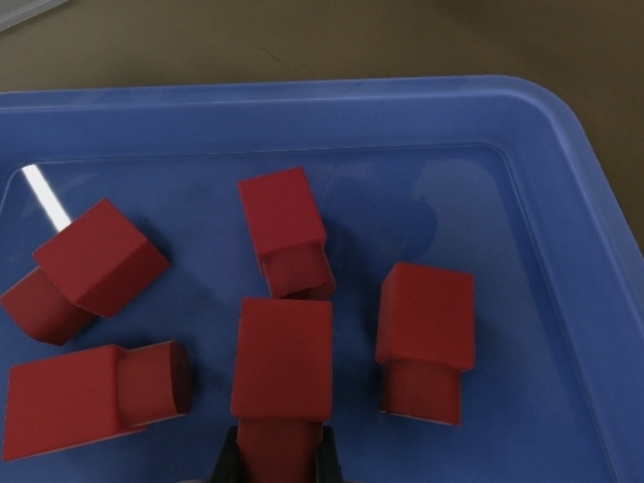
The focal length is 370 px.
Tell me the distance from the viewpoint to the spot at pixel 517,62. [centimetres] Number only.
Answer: 26.1
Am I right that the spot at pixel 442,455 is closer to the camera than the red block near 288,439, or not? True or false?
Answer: False.
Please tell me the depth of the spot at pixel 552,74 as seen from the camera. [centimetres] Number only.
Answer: 25.8
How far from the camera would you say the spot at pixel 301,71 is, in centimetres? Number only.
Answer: 24.5
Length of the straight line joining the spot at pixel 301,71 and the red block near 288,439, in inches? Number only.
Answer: 8.6
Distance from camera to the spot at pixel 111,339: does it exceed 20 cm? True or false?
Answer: False.
